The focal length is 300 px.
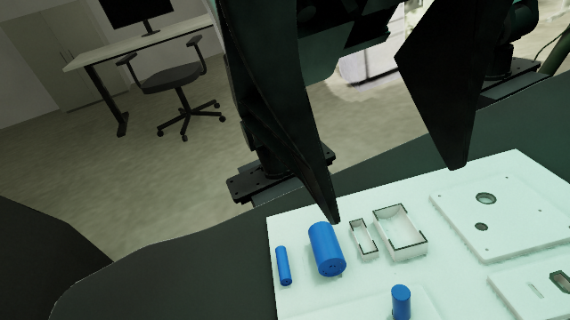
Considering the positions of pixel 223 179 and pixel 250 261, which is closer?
pixel 250 261

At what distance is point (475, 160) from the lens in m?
0.445

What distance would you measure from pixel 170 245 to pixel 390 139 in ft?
5.328

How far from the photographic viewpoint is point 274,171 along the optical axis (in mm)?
519

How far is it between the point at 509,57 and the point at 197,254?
689 millimetres

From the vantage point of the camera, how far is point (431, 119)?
172mm

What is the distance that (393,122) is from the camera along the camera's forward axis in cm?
199.0

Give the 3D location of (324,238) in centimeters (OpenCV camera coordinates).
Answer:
(4.6, 9.2, 35.3)

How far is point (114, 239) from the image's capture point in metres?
1.693

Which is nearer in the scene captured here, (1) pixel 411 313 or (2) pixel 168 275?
(1) pixel 411 313

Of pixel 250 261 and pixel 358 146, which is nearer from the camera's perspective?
pixel 250 261

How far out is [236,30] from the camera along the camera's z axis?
0.087 meters

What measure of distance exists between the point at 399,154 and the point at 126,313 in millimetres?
465

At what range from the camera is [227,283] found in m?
0.384

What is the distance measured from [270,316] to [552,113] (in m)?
0.553

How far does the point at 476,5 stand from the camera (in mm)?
123

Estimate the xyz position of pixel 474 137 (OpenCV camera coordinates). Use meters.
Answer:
(0.315, -0.038, 0.501)
